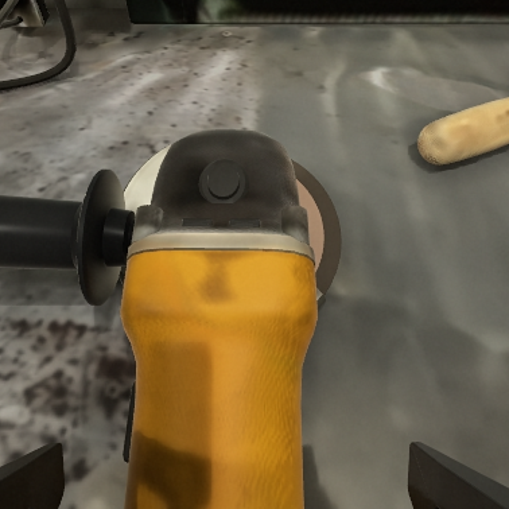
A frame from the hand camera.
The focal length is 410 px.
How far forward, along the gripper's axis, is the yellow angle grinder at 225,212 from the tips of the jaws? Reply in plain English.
The approach-axis offset between the TCP and the yellow angle grinder is 2.1 inches.
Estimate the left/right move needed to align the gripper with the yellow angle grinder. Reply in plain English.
Taken left-right from the claw, the yellow angle grinder is located 0.2 inches to the left.
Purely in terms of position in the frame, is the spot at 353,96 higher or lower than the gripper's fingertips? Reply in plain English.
The spot at 353,96 is higher in the frame.
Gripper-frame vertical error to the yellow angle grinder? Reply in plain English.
In the wrist view, the vertical jog that puts the tool tip in line with the yellow angle grinder is 2.3 inches up.
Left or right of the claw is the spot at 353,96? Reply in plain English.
To bring the tool in line with the spot at 353,96, nudge it right.
